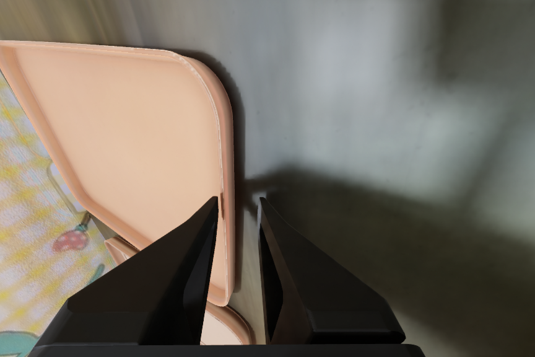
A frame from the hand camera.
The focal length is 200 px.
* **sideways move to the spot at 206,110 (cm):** left by 1.7
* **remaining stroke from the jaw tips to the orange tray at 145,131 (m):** 0.058
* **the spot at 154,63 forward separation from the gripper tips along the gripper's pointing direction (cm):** 4.4
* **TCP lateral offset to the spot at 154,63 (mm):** left by 47
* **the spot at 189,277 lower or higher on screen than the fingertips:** lower
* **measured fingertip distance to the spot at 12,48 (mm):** 297
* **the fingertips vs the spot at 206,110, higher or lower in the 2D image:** lower
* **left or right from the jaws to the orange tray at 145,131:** left
